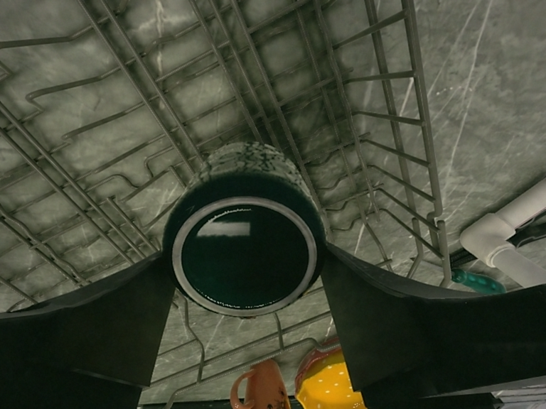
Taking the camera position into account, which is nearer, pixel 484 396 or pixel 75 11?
pixel 484 396

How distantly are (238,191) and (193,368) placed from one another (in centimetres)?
27.6

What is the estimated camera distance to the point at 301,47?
0.20 m

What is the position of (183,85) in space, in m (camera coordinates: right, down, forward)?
(-0.077, -0.102, 0.204)

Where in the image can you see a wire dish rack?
(407, 8)

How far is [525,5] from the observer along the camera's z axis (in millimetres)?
206

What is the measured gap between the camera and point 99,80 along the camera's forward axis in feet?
0.62

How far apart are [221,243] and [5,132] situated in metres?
0.23

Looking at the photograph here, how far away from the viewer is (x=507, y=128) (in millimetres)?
255

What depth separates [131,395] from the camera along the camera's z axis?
9.4cm

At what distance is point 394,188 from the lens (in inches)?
10.70

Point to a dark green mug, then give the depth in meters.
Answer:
(244,228), 0.108 meters

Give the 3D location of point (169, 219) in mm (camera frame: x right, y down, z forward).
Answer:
(-47, 7, 107)

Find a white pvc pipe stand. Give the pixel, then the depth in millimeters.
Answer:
(500, 253), 262 millimeters

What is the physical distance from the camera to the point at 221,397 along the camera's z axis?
42.4cm

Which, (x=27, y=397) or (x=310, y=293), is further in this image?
(x=310, y=293)

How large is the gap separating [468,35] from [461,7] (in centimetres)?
2.5

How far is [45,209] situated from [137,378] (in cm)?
23.6

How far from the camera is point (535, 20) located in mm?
211

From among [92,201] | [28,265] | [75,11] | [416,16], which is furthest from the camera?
[28,265]
